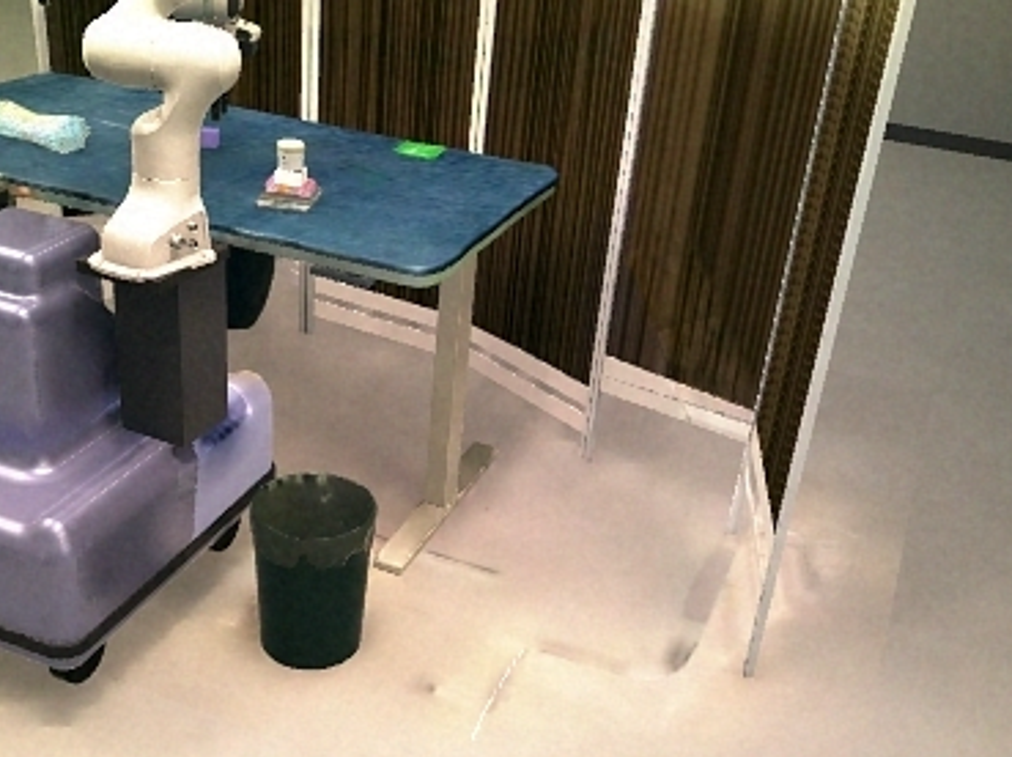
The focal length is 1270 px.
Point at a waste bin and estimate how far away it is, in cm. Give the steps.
Position in the image: (311, 621)
Opposite edges: (314, 471), (314, 668)
Apparent span = 668 - 471 = 197 px
Physical span ≈ 37.3 cm
Depth = focal length · physical span / apparent span = 1270 · 37.3 / 197 = 240.5 cm
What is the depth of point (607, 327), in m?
2.98
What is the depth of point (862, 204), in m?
2.00
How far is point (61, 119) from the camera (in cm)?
266.8
